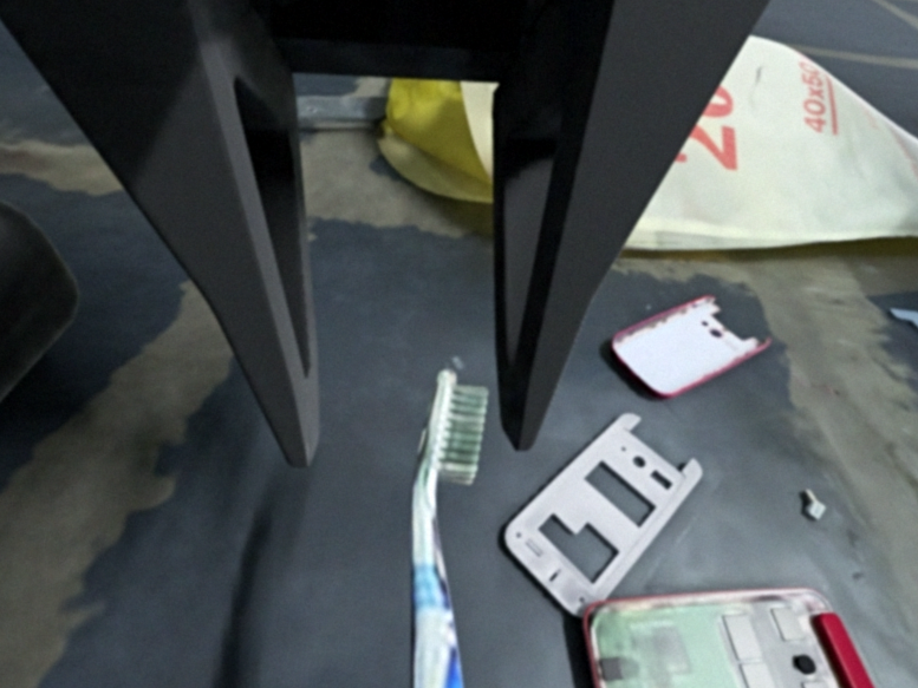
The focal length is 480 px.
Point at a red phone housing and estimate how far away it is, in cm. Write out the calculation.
Location: (688, 660)
Opposite edges: (594, 684), (859, 659)
Span in the image = √((859 − 594)² + (684 − 659)²) = 266 px
Real span ≈ 10.8 cm
Distance = focal length × real span / span in the image = 480 × 10.8 / 266 = 19.5 cm
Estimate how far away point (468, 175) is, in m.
0.432
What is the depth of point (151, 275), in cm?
31.3
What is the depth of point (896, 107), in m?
0.671
